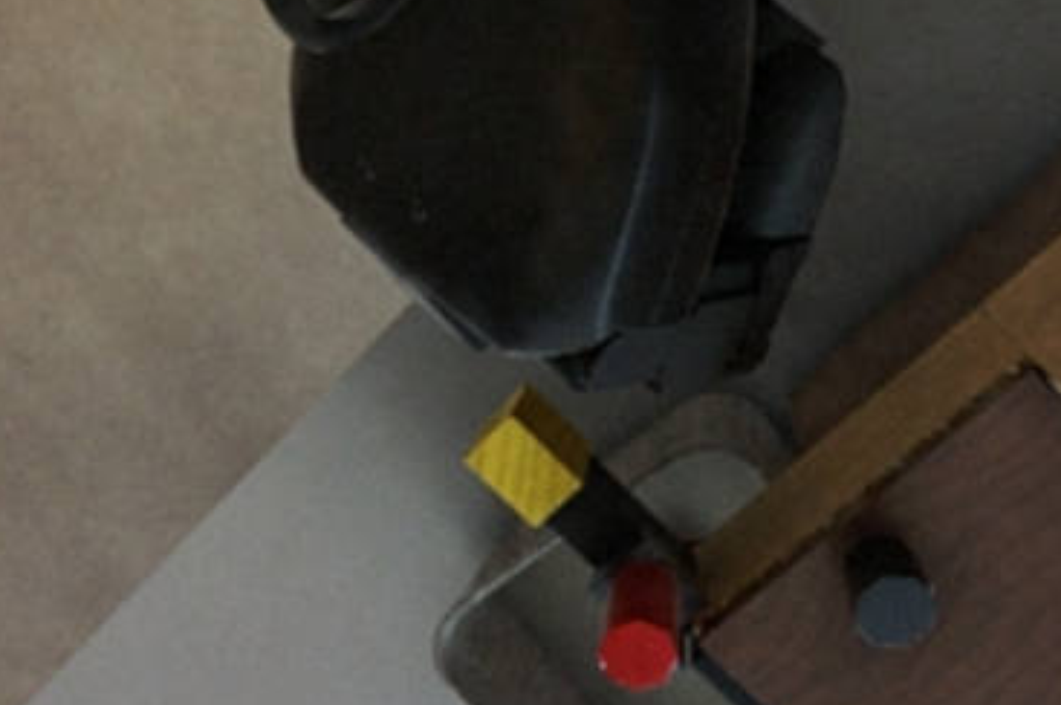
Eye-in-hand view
the dark brown wooden slab at (1019, 524) / the peg at (634, 648) distance: 0.08 metres.
the dark brown wooden slab at (1019, 524) distance from viewpoint: 0.21 metres.
